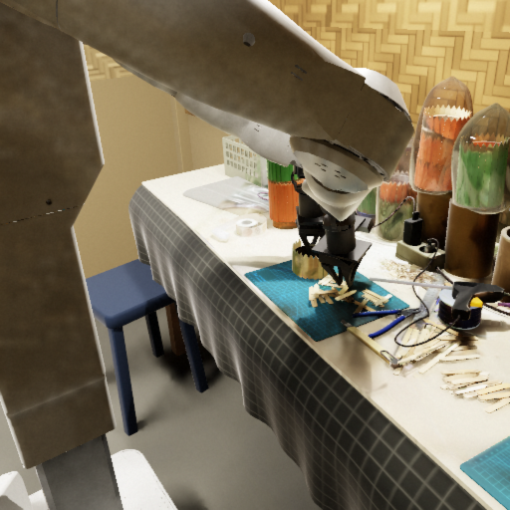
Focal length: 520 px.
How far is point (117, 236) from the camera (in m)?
2.758
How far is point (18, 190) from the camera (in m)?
0.674
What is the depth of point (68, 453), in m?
0.898
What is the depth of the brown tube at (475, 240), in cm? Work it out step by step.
Physical span ~ 10.1 cm
Opposite edges: (446, 236), (495, 243)
Apparent span = sqrt((495 - 446)**2 + (243 - 236)**2) = 49 px
Distance from the camera = focal length * physical span / apparent span = 520 * 10.1 / 49 = 107.2 cm
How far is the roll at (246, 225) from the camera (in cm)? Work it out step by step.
Physical span ~ 14.7 cm
Opposite edges: (214, 228), (266, 224)
Apparent span = sqrt((266 - 214)**2 + (228 - 224)**2) = 52 px
Distance from the camera = focal length * physical span / apparent span = 520 * 14.7 / 52 = 147.0 cm
